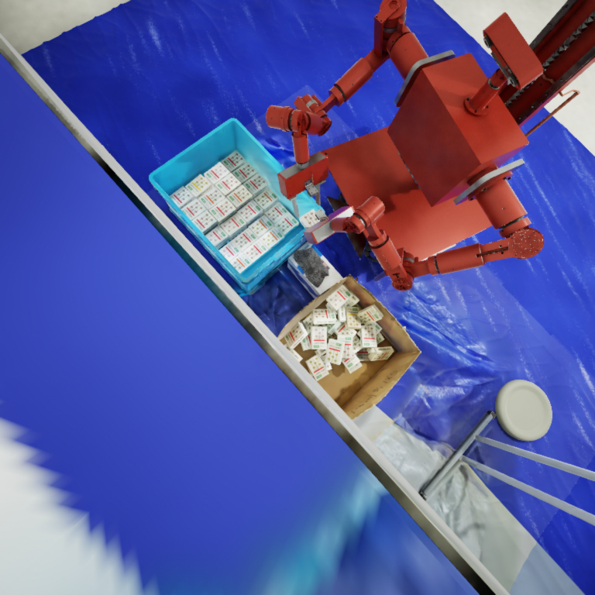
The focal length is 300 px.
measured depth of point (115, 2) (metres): 1.52
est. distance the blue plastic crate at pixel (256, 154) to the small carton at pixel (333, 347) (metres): 0.87
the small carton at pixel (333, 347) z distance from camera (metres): 1.21
